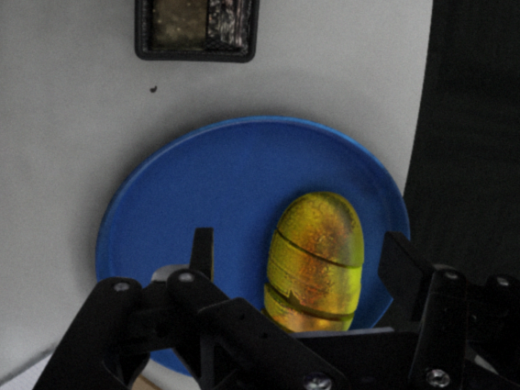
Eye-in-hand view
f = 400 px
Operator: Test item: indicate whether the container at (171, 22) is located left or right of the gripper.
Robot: Going by the photo, left.
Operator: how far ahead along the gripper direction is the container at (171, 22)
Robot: 4.0 in ahead.
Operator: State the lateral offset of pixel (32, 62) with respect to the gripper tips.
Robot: Roughly 6.3 in left for pixel (32, 62).
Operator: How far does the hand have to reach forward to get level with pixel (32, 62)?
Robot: Looks like 3.9 in.
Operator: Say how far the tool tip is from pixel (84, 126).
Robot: I estimate 6.7 in.
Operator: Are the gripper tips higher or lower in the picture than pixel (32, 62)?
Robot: In the picture, the gripper tips appear lower than pixel (32, 62).
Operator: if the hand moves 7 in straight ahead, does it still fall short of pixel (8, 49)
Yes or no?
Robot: no
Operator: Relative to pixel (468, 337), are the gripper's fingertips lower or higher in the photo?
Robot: The gripper's fingertips are higher in the photo.
